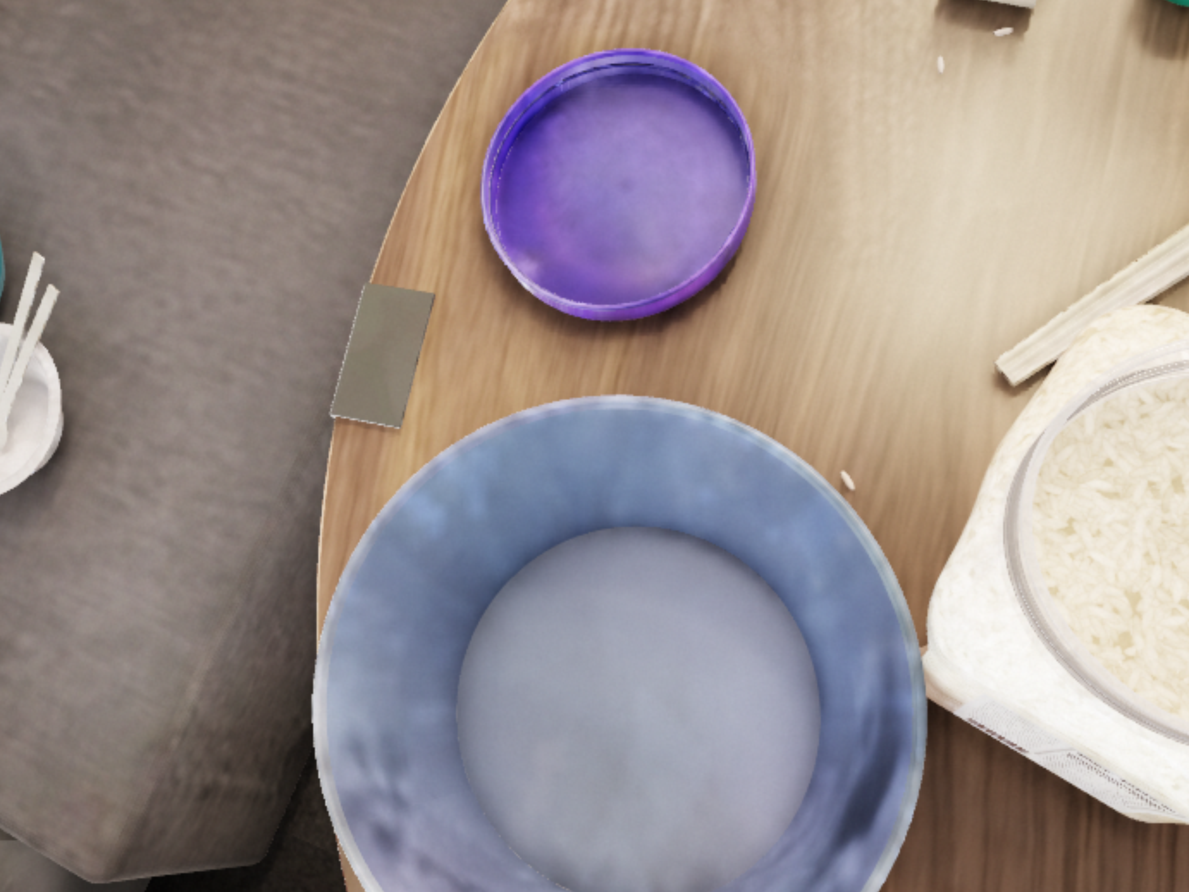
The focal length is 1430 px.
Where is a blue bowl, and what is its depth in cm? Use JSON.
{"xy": [704, 619], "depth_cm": 46.1}
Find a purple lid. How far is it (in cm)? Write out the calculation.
Position in the image: (572, 205)
Edges: (480, 184), (754, 184)
Size in pixels = 754 - 480 = 274 px
Actual size ≈ 9.4 cm
Depth = focal length * actual size / size in pixels = 1430 * 9.4 / 274 = 49.1 cm
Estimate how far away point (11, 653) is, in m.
1.233
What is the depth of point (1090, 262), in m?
0.453
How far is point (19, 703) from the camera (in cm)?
122.1
